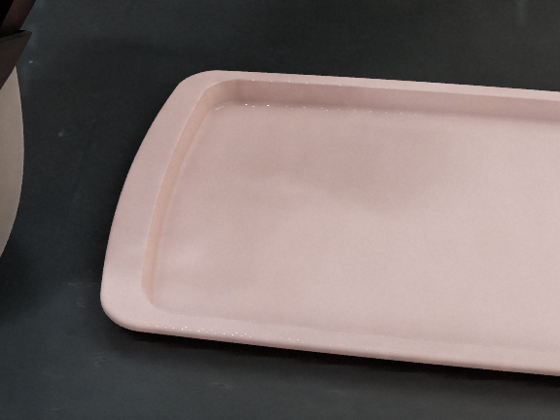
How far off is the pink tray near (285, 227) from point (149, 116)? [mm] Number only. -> 92
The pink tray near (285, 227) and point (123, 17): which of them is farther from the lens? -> point (123, 17)
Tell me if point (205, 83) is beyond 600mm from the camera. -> no
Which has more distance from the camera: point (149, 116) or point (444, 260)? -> point (149, 116)
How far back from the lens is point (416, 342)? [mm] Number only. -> 308
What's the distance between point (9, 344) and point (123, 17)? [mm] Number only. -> 208
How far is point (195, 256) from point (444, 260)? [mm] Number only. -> 86
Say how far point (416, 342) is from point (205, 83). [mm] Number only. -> 159
